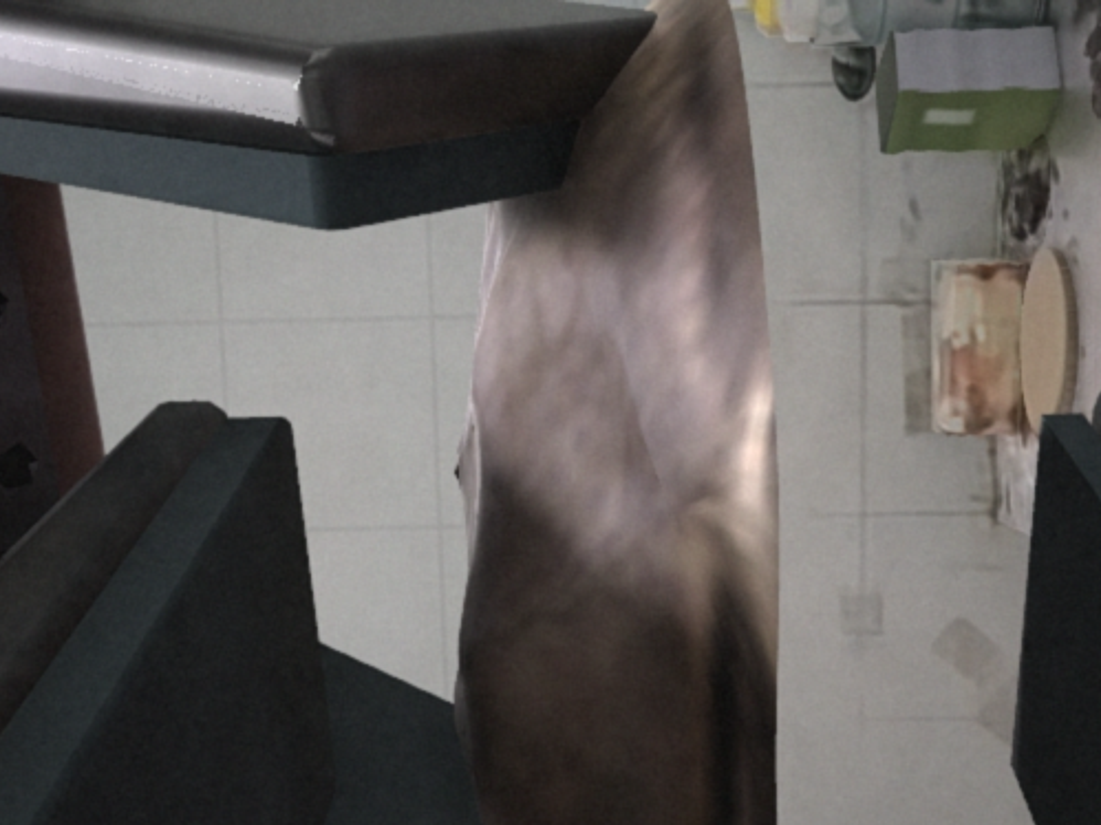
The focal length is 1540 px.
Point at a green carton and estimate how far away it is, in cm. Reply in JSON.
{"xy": [936, 100], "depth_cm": 122.2}
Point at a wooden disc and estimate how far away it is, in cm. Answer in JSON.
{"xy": [1044, 354], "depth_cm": 123.8}
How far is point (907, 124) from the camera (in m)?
1.247
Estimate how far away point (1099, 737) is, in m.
0.066
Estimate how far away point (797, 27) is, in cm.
132.9
